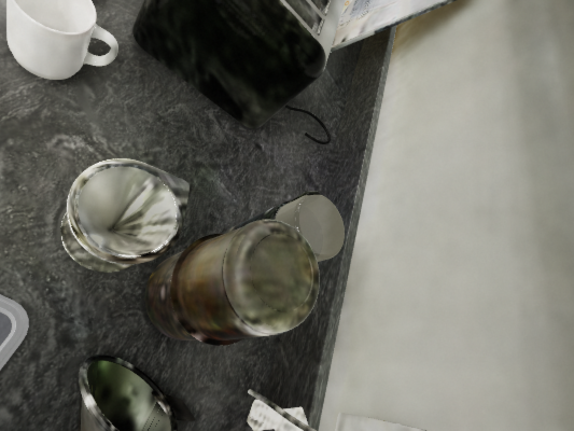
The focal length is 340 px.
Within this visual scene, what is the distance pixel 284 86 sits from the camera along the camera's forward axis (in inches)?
19.72

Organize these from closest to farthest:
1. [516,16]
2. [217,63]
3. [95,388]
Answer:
[95,388], [217,63], [516,16]

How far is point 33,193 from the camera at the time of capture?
1.229 feet

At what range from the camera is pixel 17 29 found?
35.2 centimetres

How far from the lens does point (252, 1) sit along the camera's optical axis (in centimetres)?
41.8

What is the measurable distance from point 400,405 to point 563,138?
0.325 m

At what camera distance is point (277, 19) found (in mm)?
433

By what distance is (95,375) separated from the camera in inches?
13.57

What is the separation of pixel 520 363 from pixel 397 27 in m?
0.832

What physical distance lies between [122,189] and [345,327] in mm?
325

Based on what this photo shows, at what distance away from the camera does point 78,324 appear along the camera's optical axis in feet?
1.203

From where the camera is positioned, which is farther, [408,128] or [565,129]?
[408,128]

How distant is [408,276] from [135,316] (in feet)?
1.088

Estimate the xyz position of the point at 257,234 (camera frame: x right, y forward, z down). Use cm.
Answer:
(-2.4, 28.8, 1.6)

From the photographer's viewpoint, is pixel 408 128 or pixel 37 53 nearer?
pixel 37 53

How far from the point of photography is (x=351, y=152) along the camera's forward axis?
0.655 metres

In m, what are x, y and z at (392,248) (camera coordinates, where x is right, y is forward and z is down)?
(0.144, 0.467, 0.045)
